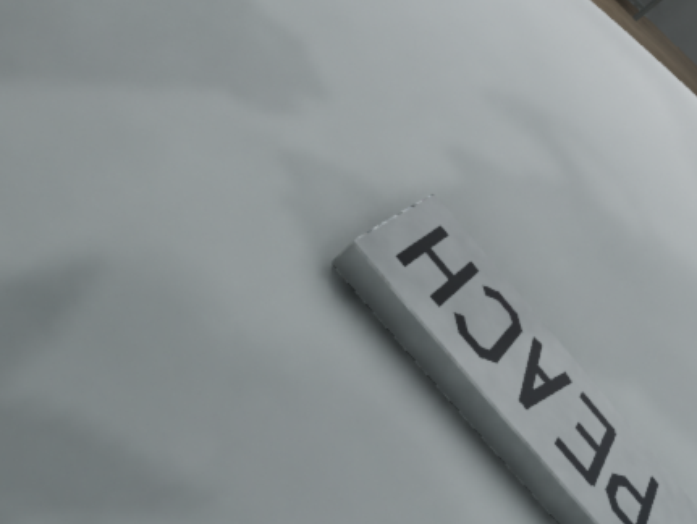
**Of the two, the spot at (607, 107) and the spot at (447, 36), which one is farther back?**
spot at (607, 107)

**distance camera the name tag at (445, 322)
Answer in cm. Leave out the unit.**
10.5

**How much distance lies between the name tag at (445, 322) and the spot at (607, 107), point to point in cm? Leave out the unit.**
16.4

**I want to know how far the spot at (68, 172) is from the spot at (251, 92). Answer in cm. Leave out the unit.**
3.9

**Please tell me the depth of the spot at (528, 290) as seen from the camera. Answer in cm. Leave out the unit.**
13.7

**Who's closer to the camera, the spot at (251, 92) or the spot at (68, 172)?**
spot at (68, 172)

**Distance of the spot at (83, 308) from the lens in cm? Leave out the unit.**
7.8

